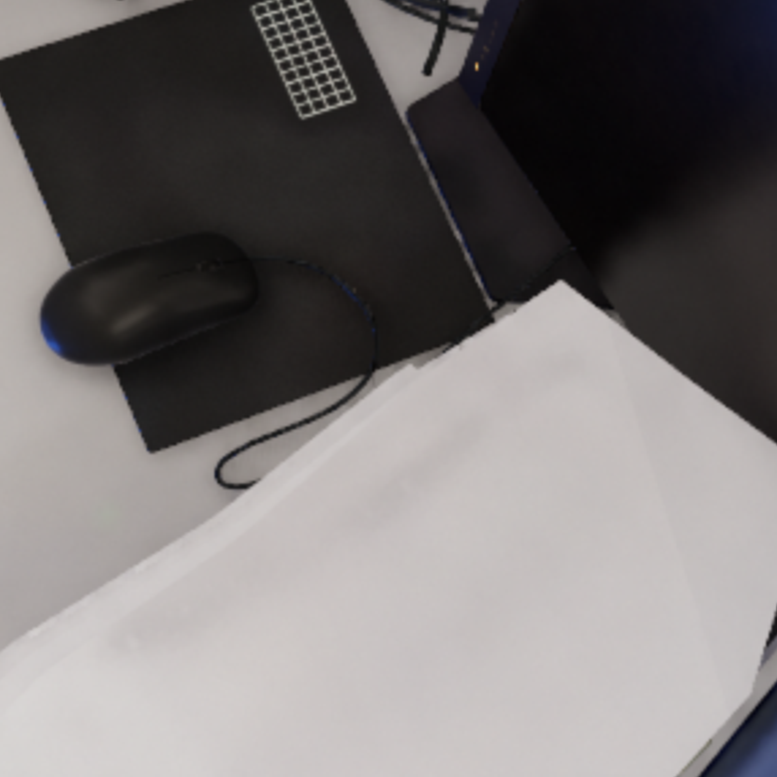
width of the black mouse at column 99, row 308? I need it in centimetres. Round it. Spell it out. Answer: Six centimetres
Range to the black mouse at column 99, row 308? I need it in centimetres. Round it. Spell it out. Answer: One hundred seventeen centimetres
In the real world, how long is the black mouse at column 99, row 308? I need it in centimetres. Round it. Spell it out. Answer: Twelve centimetres
